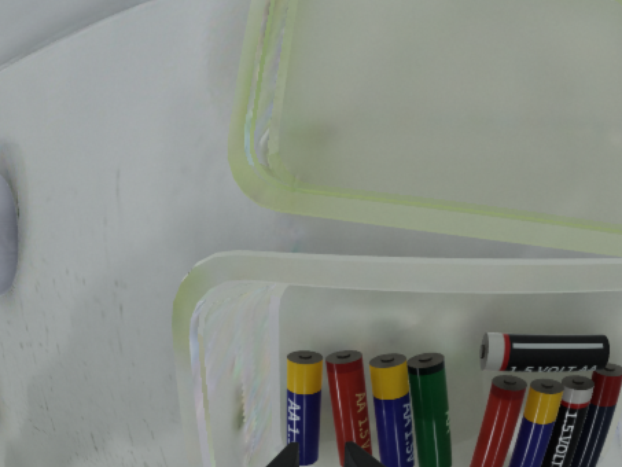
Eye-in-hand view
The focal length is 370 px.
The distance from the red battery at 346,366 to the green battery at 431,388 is 3.1 cm.
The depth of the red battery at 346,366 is 12.3 cm.
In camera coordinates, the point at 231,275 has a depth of 9.2 cm.
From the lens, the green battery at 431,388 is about 11.5 cm away.
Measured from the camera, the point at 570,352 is 10.0 cm away.
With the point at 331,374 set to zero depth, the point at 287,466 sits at -4.4 cm.
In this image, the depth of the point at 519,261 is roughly 7.3 cm.
